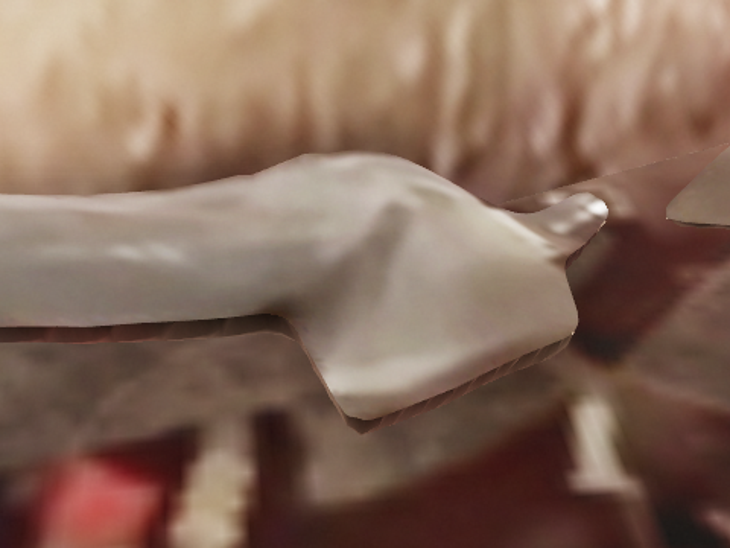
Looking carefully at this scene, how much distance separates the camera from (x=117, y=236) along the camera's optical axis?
0.686 ft

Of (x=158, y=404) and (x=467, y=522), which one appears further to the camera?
(x=158, y=404)

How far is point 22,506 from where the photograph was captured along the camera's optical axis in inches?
8.20

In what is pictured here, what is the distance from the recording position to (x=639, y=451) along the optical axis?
220 mm

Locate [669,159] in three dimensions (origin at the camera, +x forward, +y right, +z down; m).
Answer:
(0.306, 0.074, -0.028)

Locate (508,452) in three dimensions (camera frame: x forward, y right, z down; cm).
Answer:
(21.9, 2.5, 3.1)

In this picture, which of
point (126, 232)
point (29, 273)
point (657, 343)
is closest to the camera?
point (29, 273)

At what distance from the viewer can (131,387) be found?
23.4 cm

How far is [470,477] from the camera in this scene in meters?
0.214

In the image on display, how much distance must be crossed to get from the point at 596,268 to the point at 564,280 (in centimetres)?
4.3

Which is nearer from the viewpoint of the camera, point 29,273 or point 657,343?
point 29,273

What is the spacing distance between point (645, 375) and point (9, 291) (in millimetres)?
118

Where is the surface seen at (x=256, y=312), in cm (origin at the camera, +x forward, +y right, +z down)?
(20.1, -1.7, 0.6)

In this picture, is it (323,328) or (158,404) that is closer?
(323,328)

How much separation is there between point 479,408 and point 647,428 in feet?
0.098

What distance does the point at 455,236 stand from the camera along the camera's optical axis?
226 mm

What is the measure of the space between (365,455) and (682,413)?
0.191 ft

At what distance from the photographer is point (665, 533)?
0.668 ft

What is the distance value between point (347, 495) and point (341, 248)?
0.137ft

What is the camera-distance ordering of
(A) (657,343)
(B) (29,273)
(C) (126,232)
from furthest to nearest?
(A) (657,343)
(C) (126,232)
(B) (29,273)

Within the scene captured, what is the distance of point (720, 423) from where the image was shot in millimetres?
226

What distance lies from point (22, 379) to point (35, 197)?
40mm

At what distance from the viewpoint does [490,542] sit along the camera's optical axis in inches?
7.94
